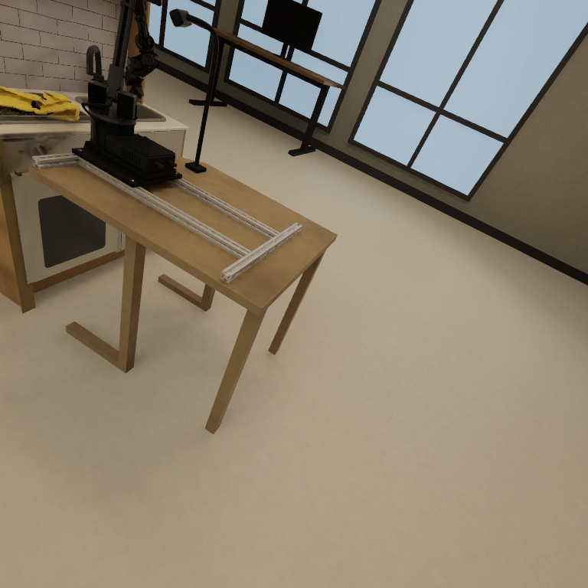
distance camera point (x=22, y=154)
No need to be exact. Approx. 77 centimetres.
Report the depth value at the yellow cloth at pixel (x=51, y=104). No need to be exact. Approx. 87 centimetres.
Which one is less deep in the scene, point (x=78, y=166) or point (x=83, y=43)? Point (x=78, y=166).
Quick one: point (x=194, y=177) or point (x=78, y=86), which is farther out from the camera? Point (x=78, y=86).
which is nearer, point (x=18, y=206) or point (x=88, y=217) Point (x=18, y=206).
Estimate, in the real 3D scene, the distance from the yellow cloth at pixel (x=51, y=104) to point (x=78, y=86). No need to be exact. Approx. 28 centimetres.
